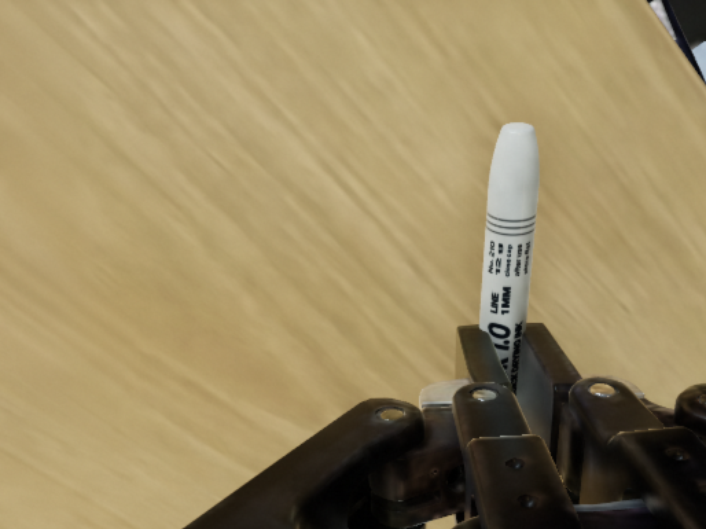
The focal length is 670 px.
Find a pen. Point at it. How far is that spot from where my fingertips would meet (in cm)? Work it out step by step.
Where the fingertips would meet: pixel (498, 360), depth ≈ 17.4 cm
Pen: pixel (508, 204), depth ≈ 14.4 cm
Ahead = object depth - fingertip depth = 14.4 - 17.4 = -3.0 cm
Right of the fingertips ≈ -0.3 cm
Down from the fingertips ≈ -3.5 cm
Straight-line distance = √(ahead² + right² + down²) = √((-3.0)² + (-0.3)² + (-3.5)²) = 4.6 cm
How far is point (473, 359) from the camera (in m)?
0.151
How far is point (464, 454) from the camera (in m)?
0.111
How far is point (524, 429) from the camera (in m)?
0.115
